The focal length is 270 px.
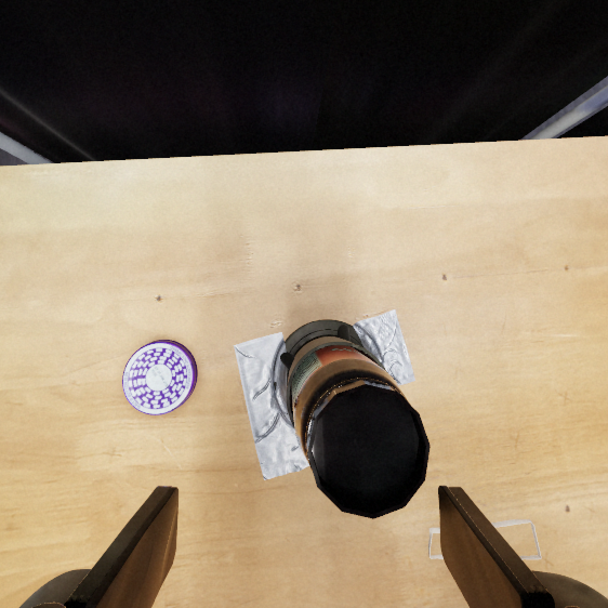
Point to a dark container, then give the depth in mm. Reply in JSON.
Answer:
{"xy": [370, 447], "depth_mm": 155}

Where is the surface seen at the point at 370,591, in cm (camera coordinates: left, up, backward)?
(-5.8, -24.6, -29.0)

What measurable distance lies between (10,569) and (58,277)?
0.826ft

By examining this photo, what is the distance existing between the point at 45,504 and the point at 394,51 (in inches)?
30.02

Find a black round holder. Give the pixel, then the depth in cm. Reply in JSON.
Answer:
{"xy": [308, 336], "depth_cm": 27.2}

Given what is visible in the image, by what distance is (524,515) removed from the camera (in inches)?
11.75

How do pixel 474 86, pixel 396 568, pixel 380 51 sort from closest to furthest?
pixel 396 568
pixel 380 51
pixel 474 86

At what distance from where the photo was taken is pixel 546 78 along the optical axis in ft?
1.581

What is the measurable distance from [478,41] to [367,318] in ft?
1.726

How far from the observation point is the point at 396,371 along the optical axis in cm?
28.6

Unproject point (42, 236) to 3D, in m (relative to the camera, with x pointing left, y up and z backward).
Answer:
(0.264, 0.073, -0.258)

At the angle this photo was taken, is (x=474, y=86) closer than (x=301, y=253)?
No

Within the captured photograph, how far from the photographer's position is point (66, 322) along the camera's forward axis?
263 mm

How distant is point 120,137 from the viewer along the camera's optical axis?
1.954 ft

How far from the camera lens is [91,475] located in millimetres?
270

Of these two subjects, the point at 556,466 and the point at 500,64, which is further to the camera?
the point at 500,64

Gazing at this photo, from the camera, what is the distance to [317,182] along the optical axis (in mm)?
274

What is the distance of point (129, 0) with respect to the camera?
0.942 ft

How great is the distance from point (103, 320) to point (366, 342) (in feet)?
0.844
